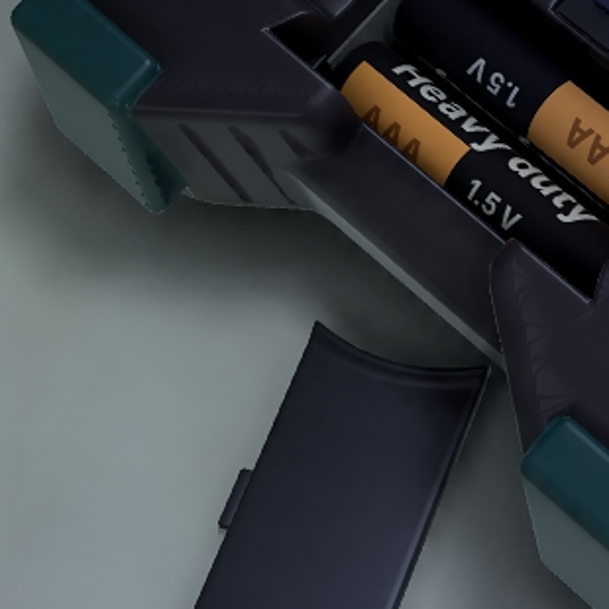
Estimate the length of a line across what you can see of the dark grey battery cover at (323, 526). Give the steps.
Physical size ≈ 2.4 cm
Edges: (232, 491), (416, 563)
Size in pixels = √((416 − 232)² + (563 − 491)²) = 198 px
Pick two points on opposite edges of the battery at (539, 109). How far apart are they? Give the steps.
Physical size ≈ 1.0 cm
Edges: (516, 139), (572, 68)
Size in pixels = √((572 − 516)² + (139 − 68)²) = 90 px
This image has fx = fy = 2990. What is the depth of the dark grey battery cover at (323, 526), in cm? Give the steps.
Distance from the camera = focal length × physical size / size in pixels = 2990 × 2.4 / 198 = 36.2 cm
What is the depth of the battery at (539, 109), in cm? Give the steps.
Distance from the camera = focal length × physical size / size in pixels = 2990 × 1.0 / 90 = 33.2 cm
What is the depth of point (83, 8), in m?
0.345
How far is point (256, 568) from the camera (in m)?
0.341
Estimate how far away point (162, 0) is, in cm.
34.4
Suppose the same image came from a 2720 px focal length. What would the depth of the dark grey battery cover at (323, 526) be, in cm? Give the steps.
Distance from the camera = focal length × physical size / size in pixels = 2720 × 2.4 / 198 = 33.0 cm
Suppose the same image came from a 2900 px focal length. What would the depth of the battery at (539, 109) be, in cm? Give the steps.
Distance from the camera = focal length × physical size / size in pixels = 2900 × 1.0 / 90 = 32.2 cm
